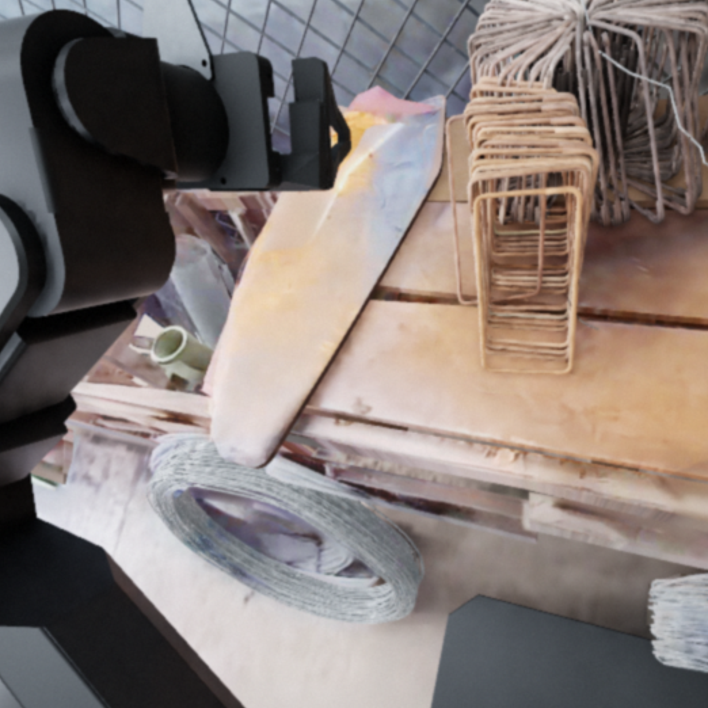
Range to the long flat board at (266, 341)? 680 mm.
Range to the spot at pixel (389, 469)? 1607 mm.
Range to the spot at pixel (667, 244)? 557 mm.
